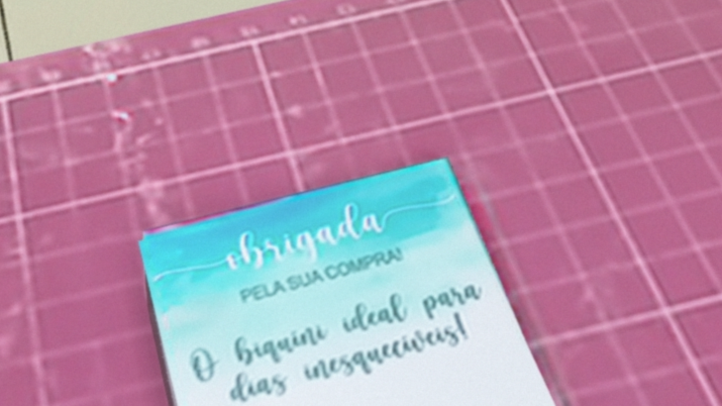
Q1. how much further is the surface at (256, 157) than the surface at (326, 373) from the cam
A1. About 4.6 cm

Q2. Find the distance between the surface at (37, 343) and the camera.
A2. About 19.2 cm

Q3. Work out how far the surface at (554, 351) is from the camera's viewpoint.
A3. About 18.9 cm

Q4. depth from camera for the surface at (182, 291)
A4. About 17.8 cm

